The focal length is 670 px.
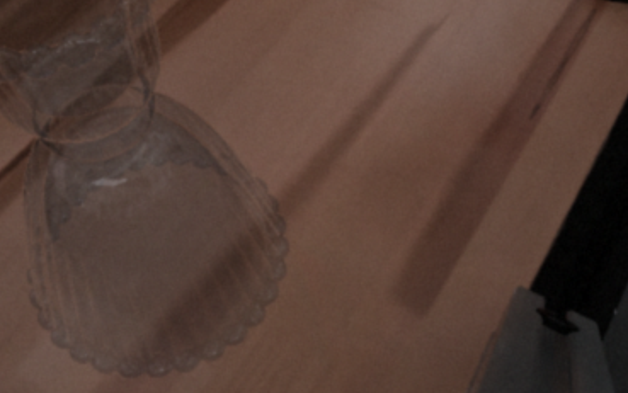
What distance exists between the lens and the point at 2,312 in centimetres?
17.4

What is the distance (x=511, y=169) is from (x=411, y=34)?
62 millimetres

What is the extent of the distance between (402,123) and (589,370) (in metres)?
0.108

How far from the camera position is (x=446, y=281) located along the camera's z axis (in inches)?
6.96

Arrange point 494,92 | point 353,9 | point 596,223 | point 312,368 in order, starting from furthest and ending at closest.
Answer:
1. point 353,9
2. point 494,92
3. point 596,223
4. point 312,368

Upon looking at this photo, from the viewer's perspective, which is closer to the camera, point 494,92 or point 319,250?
point 319,250

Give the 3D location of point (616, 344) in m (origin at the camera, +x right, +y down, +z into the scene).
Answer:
(0.449, 0.220, 1.012)

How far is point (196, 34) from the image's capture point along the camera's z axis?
23.2 cm

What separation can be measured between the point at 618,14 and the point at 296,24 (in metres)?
0.108

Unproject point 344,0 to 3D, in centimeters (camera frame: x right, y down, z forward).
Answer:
(1.1, -6.9, 23.9)

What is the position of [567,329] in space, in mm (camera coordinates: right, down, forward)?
(52, 27, 139)

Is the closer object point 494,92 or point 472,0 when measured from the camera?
point 494,92

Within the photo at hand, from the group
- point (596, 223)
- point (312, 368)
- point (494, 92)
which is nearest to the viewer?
point (312, 368)

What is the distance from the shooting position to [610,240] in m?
0.188

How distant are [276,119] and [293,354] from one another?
0.253 feet

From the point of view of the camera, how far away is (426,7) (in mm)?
236

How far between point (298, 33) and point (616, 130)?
0.105 meters

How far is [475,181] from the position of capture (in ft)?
0.638

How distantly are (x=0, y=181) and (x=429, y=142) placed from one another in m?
0.131

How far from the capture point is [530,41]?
22.5 centimetres

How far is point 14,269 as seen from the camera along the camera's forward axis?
18.1 cm

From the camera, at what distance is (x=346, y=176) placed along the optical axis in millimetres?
196

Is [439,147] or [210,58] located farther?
[210,58]
